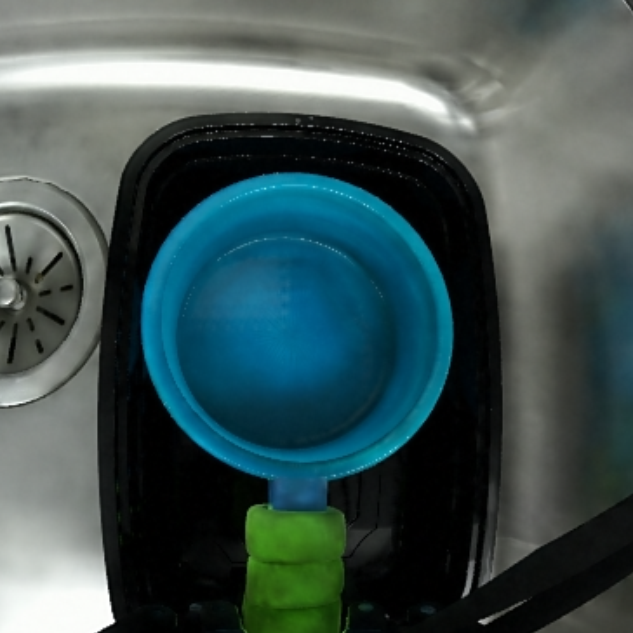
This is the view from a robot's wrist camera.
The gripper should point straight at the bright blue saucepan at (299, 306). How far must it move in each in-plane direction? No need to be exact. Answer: 0.00 m to the right and 0.12 m up.
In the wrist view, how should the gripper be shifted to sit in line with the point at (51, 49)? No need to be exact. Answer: Move the gripper 0.12 m to the left and 0.25 m up.
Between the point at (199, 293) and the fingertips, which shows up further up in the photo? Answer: The point at (199, 293) is further up in the photo.
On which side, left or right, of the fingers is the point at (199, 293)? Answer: My answer: left.
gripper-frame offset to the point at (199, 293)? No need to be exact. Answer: Measured from the fingertips in the end effector's frame, the point at (199, 293) lies 0.04 m to the left, 0.12 m up and 0.02 m forward.
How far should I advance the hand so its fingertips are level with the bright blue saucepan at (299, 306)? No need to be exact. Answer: 0.03 m forward.
